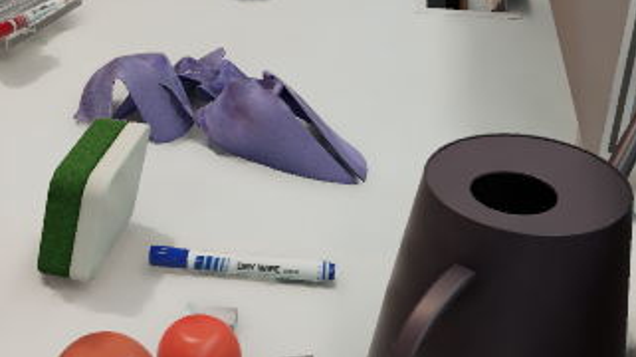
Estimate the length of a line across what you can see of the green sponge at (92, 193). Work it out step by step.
Actual size ~ 12.1 cm
Endpoints: (74, 279), (108, 119)
Size in pixels = sqrt((108 - 74)**2 + (279 - 119)**2) = 164 px
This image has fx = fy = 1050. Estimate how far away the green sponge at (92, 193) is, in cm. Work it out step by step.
Depth = focal length * actual size / size in pixels = 1050 * 12.1 / 164 = 77.5 cm
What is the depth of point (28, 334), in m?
0.72
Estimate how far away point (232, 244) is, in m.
0.81
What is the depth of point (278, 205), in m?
0.86
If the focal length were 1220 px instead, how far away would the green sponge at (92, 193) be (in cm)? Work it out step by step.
Depth = focal length * actual size / size in pixels = 1220 * 12.1 / 164 = 90.0 cm
